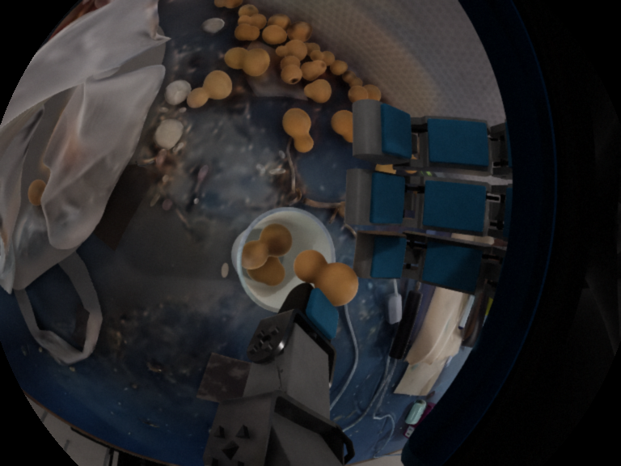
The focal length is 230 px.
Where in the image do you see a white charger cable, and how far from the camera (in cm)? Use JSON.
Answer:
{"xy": [394, 301], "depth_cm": 28.9}

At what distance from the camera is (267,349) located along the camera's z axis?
71mm

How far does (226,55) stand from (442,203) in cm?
24.9

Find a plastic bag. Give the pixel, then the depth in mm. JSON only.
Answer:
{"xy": [121, 66], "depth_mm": 133}

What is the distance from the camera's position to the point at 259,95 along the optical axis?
0.21 metres

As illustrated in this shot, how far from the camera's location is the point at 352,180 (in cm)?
9.5

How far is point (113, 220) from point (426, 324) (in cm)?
42.9

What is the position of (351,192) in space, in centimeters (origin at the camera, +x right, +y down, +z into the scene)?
(1.8, -1.8, 9.6)

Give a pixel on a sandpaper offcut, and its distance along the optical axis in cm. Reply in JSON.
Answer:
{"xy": [107, 230], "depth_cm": 14.2}

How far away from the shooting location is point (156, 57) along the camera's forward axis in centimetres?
15.3

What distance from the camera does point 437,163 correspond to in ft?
0.30

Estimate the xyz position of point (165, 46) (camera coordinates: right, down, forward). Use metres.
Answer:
(-0.164, -0.210, 0.155)

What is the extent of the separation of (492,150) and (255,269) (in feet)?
0.60

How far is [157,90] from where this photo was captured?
5.81 inches

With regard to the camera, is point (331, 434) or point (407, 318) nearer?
point (331, 434)

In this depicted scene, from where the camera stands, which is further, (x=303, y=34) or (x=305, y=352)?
(x=303, y=34)

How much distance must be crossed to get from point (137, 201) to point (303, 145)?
0.562 feet

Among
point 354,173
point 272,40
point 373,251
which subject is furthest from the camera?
point 272,40

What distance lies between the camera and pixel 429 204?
0.10 metres

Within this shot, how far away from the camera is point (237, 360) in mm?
195
